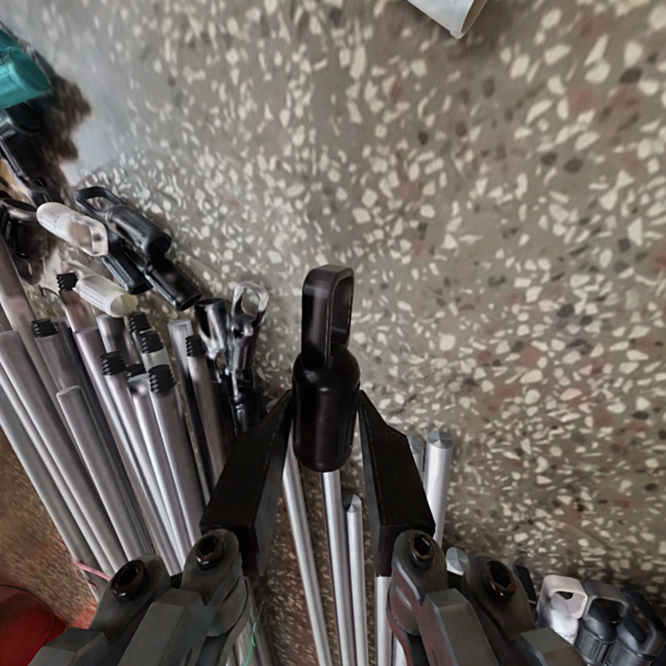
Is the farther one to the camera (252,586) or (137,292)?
(252,586)

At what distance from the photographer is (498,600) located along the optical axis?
0.05 metres

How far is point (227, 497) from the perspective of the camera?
66mm

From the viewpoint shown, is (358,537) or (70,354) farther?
(70,354)

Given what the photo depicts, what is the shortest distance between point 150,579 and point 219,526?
13 millimetres

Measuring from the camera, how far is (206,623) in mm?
48

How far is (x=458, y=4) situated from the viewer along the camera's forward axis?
12.2cm

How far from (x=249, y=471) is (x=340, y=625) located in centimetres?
45.0

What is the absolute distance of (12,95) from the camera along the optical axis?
21.2 cm

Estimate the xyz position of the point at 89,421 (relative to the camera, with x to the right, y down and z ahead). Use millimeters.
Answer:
(-287, 103, 319)

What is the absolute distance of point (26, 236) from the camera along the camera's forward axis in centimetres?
27.9

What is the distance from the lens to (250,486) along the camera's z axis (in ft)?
0.23

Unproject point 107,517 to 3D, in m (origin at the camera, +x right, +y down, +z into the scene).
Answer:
(-0.319, 0.261, 0.389)

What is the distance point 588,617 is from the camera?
240mm

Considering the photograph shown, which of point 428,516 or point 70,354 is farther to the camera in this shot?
point 70,354

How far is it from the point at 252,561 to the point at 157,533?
0.44 m

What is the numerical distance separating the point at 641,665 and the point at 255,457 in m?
0.40

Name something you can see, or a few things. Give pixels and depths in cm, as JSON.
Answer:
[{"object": "white plastic cap", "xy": [76, 225], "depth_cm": 22.5}, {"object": "black plastic cap", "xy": [328, 385], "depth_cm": 9.5}, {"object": "teal plastic cap", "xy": [0, 73], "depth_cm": 20.0}, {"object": "uncapped gray pole", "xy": [356, 566], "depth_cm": 31.1}]
